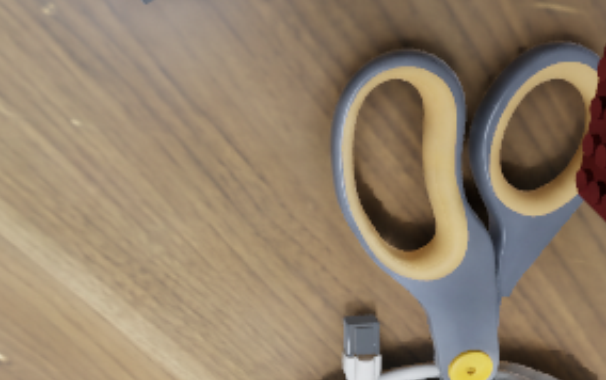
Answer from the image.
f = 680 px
Input: need distance the spot at <69, 370> to the grey scissors near <474, 291>
Answer in metres.
Output: Approximately 0.152 metres.
Input: The spot at <67, 71> to the spot at <82, 327>, how far (metres)?
Output: About 0.101 metres, straight-line.
Input: How far apart, point to point, are the spot at <301, 41> and the spot at <103, 210> (metres)?
Output: Roughly 0.083 metres in a straight line.
